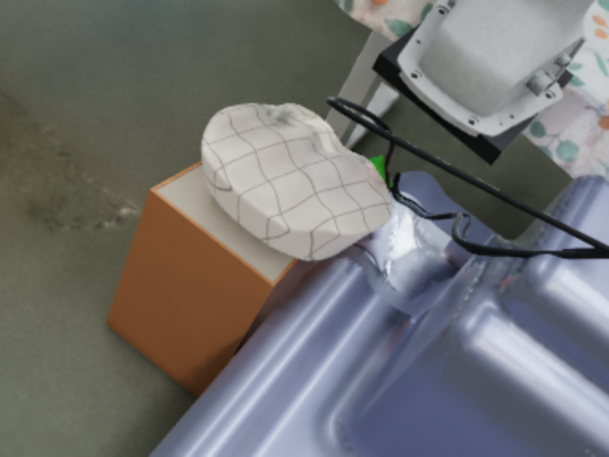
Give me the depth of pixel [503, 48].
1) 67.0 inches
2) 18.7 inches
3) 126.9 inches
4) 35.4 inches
4) 35.4 inches
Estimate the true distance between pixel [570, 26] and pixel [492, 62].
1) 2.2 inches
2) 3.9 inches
2) 3.9 inches
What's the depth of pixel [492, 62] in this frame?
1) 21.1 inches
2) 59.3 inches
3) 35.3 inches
3) 35.3 inches
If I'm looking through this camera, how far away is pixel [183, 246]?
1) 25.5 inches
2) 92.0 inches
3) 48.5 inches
3) 48.5 inches
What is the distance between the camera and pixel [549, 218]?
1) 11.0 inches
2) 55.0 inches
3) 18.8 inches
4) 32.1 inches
4) 32.1 inches
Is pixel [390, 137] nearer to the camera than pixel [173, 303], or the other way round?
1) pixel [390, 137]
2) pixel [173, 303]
1) pixel [390, 137]
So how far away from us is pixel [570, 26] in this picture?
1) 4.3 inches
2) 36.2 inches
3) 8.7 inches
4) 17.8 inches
2) 36.2 inches
